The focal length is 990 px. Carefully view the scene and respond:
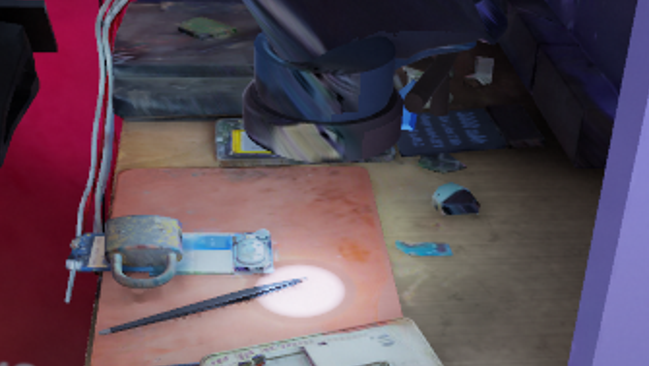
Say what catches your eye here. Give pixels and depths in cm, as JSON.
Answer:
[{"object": "blue-white circuit board", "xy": [260, 252], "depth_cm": 70.9}]

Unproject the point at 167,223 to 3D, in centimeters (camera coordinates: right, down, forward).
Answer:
(-10.9, 2.9, 72.2)

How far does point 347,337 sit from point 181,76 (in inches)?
15.42

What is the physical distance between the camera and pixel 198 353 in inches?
24.78

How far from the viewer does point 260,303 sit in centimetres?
67.6

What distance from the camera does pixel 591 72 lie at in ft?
2.957

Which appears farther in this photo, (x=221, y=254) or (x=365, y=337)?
(x=221, y=254)

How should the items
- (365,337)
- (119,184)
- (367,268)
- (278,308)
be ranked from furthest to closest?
1. (119,184)
2. (367,268)
3. (278,308)
4. (365,337)

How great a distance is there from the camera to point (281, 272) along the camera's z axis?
70.8cm

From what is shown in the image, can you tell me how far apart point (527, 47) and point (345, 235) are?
0.352 metres

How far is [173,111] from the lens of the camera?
2.984ft

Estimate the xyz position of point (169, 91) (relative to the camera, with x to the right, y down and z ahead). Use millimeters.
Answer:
(-134, -79, 907)

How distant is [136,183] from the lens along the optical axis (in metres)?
0.809

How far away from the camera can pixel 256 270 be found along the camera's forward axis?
700mm

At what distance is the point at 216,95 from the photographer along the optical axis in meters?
0.909

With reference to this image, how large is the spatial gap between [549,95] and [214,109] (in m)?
0.309

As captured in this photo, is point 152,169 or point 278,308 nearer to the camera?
point 278,308

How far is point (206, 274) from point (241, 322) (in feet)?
0.193
